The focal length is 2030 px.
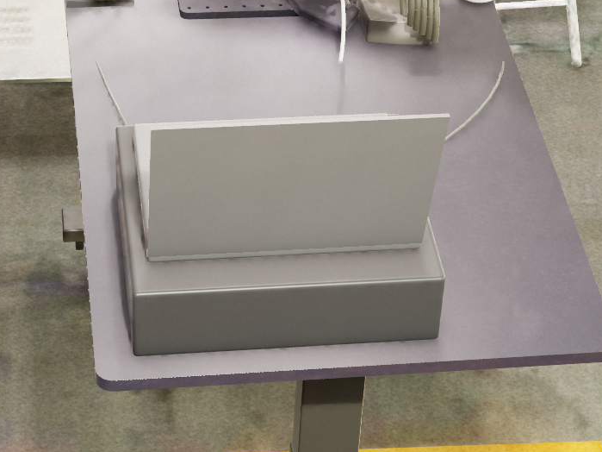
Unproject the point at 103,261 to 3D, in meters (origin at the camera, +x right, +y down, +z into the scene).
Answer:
(-0.233, 0.042, 2.403)

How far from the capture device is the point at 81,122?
2.608 metres

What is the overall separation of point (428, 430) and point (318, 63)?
0.906 m

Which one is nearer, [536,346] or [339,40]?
[536,346]

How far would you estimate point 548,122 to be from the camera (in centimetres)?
409.3

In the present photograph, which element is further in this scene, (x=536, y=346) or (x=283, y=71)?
(x=283, y=71)

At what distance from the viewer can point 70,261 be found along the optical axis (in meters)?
3.707

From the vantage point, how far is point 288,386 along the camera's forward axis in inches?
137.20

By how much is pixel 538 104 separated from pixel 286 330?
1.957 m

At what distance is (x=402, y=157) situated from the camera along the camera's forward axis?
2154 mm

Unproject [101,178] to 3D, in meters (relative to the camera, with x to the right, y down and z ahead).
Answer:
(-0.248, -0.059, 2.524)

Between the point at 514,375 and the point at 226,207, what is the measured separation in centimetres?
143.9

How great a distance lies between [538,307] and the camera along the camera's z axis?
93.56 inches

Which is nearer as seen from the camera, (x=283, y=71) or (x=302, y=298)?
(x=302, y=298)

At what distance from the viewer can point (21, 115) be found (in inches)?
158.96

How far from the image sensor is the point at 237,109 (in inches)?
104.20

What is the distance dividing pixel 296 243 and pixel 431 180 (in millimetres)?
176

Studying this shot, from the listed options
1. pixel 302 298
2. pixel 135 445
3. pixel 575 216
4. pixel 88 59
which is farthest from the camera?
pixel 575 216

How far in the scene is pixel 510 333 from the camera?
7.676 ft

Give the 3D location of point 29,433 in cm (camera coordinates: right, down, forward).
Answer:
(-45.1, 34.4, 337.3)

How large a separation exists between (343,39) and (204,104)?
0.201m

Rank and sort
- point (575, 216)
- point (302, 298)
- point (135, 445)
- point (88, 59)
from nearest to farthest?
point (302, 298) → point (88, 59) → point (135, 445) → point (575, 216)

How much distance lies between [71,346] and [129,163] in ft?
3.911
